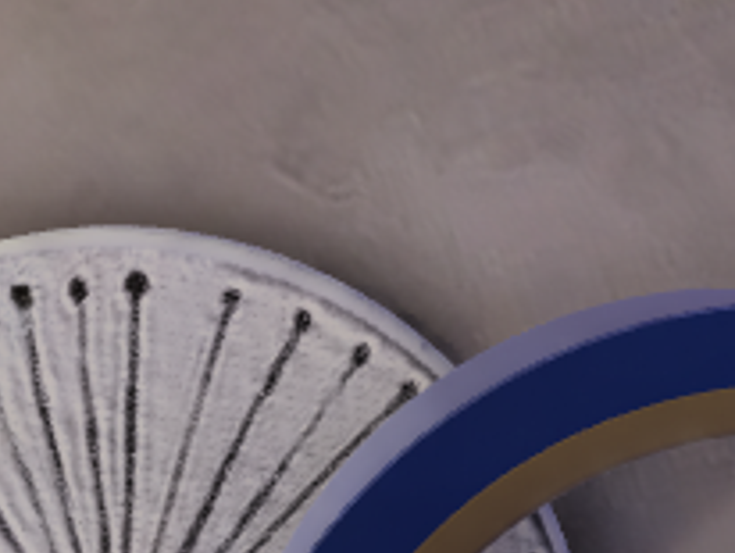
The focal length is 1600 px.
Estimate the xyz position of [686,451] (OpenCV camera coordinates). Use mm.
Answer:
(36, 20, 180)

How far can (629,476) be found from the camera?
180 mm

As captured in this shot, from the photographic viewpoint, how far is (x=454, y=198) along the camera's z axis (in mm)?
177

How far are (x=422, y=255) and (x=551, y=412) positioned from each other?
0.055 metres

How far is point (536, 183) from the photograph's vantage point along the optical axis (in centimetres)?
17.7

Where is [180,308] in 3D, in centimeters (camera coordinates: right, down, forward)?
(-2.0, 0.3, 17.0)

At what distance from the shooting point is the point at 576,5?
176mm

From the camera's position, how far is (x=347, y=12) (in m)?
0.176

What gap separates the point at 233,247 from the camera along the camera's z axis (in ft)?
0.558

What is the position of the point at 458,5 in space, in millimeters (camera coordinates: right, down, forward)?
(10, -30, 176)

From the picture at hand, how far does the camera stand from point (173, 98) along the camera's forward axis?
0.176 m

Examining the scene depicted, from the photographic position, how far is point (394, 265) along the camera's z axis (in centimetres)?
17.8

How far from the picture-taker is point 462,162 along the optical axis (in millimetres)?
177
